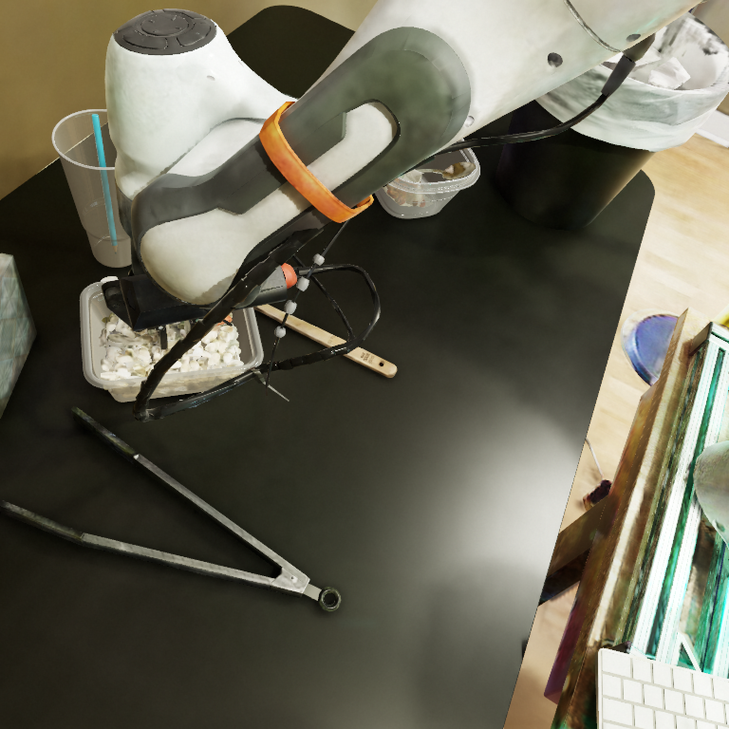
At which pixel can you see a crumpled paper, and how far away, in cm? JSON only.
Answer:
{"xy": [678, 75], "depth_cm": 88.1}

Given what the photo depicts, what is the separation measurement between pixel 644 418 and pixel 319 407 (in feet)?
1.430

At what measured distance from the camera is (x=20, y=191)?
0.854 metres

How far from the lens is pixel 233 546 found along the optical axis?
2.146 ft

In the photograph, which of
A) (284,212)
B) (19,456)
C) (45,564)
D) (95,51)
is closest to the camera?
(284,212)

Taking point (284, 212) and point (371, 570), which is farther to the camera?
point (371, 570)

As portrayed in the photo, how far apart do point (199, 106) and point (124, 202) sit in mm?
119

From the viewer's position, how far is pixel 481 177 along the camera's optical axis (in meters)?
1.083

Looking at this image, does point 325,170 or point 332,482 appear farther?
point 332,482

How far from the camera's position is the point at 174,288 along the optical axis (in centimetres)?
43.2

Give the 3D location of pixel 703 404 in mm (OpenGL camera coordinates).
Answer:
(402, -48, -775)

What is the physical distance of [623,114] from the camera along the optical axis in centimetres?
82.5

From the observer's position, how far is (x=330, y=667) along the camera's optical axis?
0.610 m

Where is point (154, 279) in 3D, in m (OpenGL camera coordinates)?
(-0.141, 0.057, -0.440)

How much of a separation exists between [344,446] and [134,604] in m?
0.268

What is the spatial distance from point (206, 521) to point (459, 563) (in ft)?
0.881

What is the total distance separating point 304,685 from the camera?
0.597m

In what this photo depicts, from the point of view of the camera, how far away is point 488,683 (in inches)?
24.88
